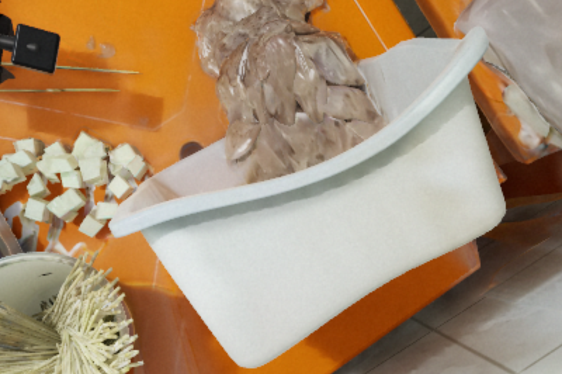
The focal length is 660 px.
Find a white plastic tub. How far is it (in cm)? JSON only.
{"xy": [367, 235], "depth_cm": 57.0}
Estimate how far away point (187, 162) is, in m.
0.883
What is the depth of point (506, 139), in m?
0.987
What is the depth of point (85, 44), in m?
0.879
